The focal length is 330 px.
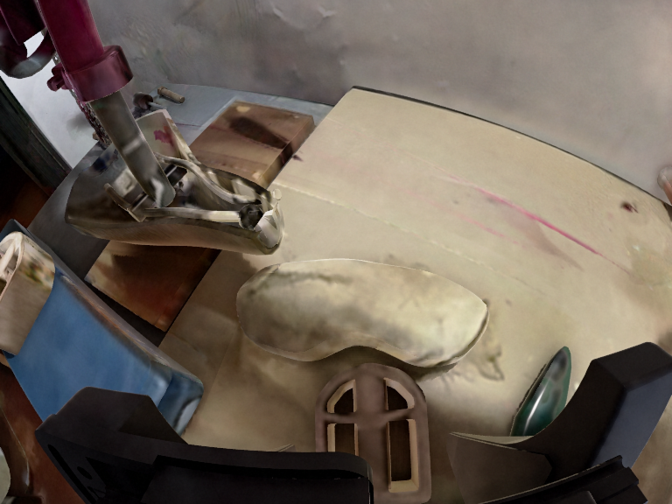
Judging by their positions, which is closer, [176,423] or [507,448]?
[507,448]

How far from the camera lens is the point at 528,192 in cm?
25.5

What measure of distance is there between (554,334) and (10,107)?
120.3 cm

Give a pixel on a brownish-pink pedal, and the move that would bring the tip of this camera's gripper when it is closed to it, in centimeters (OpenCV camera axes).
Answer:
(369, 402), offset (0.0, -1.6, 2.1)

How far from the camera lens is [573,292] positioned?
0.678ft

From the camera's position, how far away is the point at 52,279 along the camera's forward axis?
0.602 feet

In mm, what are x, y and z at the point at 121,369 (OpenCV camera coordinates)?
(-117, 64, 147)

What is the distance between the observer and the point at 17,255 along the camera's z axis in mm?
162

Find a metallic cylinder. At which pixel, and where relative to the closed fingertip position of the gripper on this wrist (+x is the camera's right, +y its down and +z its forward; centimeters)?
[139, 101], offset (-30.0, -31.0, 24.7)

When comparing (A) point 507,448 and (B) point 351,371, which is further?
(B) point 351,371

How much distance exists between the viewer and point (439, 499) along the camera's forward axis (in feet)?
0.506

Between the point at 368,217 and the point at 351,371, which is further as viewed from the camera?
the point at 368,217

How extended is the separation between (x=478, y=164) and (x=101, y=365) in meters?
0.325

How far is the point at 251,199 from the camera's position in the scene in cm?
17.1

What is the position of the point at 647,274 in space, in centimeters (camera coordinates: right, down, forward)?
(27.6, 2.0, 20.2)

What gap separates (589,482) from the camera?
0.095 feet

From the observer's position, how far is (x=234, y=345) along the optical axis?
0.217m

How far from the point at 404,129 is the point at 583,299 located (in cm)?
22.3

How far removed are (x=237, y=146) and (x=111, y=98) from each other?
16.1 centimetres
